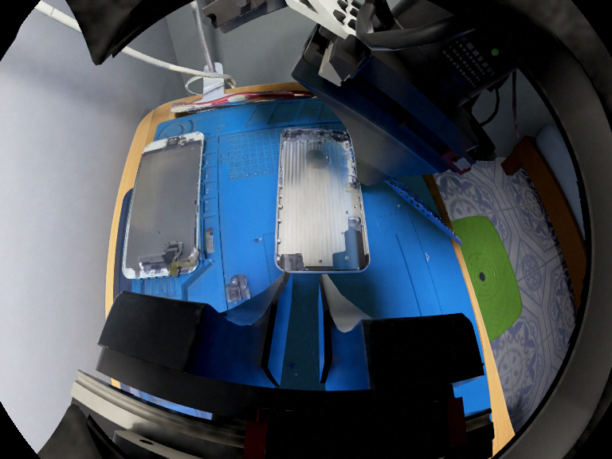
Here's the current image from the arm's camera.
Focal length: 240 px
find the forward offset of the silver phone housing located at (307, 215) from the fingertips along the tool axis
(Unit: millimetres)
~73 mm.
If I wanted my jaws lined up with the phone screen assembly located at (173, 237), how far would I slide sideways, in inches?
Left 4.3 in.
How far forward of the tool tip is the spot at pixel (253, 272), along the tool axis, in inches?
~0.9 in.
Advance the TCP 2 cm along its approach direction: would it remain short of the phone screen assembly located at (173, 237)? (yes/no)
Yes.
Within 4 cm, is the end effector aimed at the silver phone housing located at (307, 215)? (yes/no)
Yes.
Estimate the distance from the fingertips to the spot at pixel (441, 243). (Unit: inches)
~5.9 in.
